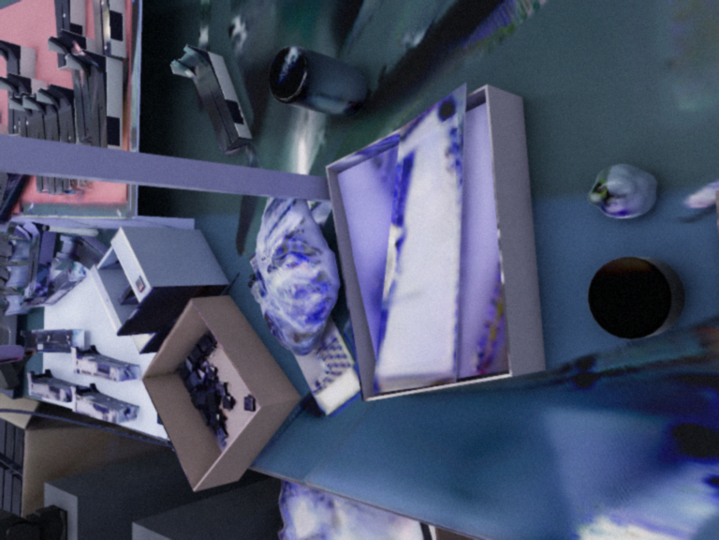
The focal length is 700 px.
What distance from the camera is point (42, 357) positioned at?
149.3 cm

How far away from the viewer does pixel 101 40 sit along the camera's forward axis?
1.063 meters

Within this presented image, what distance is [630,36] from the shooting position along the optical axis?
0.690 metres

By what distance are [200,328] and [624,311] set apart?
68.0cm

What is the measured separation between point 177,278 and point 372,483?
40.3cm

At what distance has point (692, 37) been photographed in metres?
0.653

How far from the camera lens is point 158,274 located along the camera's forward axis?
1.005 metres

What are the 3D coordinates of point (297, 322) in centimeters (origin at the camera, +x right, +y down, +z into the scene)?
(-7.5, 6.4, 84.2)

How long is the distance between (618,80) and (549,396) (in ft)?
1.090

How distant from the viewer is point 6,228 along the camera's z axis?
1.335 m

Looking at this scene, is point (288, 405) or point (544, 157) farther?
point (288, 405)

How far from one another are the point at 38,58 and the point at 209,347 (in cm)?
62.1

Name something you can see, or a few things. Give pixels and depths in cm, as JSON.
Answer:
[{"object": "shallow open box", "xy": [514, 288], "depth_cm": 71.4}, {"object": "brown cardboard box", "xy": [199, 447], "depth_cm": 108.3}]

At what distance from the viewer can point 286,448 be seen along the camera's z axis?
101.2 cm

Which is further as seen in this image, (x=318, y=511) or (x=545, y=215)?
(x=318, y=511)

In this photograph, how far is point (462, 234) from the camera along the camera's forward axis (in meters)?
0.752

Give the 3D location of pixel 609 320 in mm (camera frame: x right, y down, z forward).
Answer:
(234, 47, 654)

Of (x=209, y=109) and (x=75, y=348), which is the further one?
(x=75, y=348)
